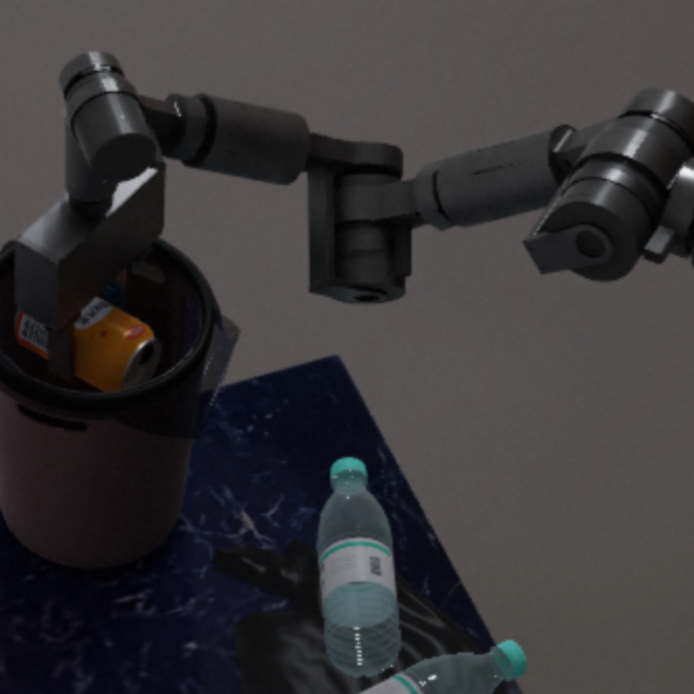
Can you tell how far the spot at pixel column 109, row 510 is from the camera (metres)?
3.80
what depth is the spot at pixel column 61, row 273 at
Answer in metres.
3.60
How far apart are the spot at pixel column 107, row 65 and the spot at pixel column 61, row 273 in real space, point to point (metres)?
0.19
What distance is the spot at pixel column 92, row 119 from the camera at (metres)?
3.48
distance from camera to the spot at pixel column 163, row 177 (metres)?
3.68
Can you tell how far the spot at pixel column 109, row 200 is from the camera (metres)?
3.62
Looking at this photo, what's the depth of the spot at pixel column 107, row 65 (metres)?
3.52
